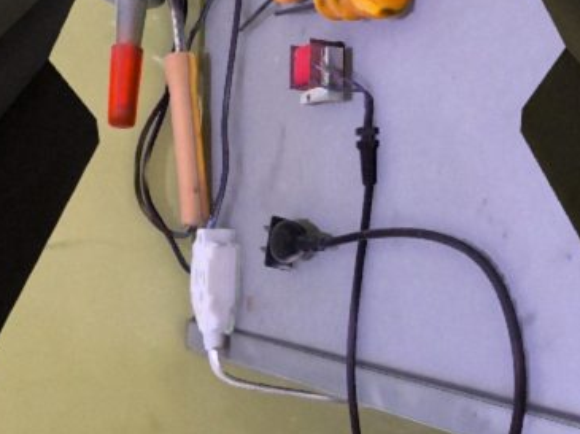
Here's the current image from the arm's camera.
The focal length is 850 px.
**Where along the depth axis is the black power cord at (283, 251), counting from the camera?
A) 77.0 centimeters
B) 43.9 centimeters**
B

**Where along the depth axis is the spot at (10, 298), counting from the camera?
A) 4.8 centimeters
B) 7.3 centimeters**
B

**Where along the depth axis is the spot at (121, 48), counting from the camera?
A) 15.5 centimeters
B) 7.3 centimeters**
A

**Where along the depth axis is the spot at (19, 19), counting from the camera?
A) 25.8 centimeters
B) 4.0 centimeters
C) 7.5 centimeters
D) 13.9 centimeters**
C

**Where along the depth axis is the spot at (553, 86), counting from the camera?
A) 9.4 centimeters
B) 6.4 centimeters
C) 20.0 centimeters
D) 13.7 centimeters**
A

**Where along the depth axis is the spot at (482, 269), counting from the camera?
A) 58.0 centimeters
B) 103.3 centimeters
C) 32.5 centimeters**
C

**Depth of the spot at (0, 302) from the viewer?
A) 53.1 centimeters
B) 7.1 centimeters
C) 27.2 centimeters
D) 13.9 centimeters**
B

